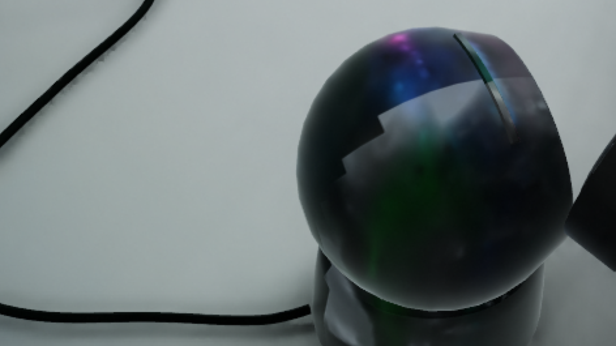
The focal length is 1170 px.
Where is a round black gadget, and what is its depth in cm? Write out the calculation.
Position in the image: (414, 218)
Edge pixels: (308, 225), (572, 194)
Span in pixels = √((572 - 308)² + (225 - 194)²) = 266 px
Physical span ≈ 8.5 cm
Depth = focal length · physical span / span in pixels = 1170 · 8.5 / 266 = 37.4 cm
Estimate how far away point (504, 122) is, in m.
0.35
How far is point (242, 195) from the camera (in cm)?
49.4
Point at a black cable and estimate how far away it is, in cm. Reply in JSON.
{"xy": [75, 68], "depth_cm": 52.7}
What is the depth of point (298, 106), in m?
0.52
